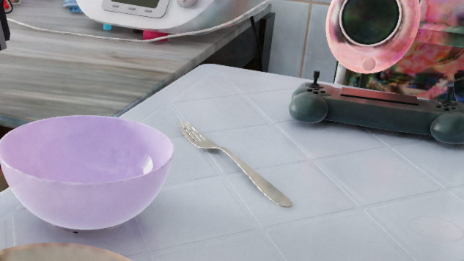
Operator: How wide does the purple bowl at (63, 172) measure?
(A) 0.133 m
(B) 0.215 m
Robot: A
Operator: Distance of the black game controller at (306, 109) relative to the purple bowl at (63, 172)?
(A) 0.650 m
(B) 0.332 m
Robot: B
Operator: Find the depth of the purple bowl at (63, 172).
(A) 0.232 m
(B) 0.643 m
(C) 0.386 m
(D) 0.139 m
Robot: B
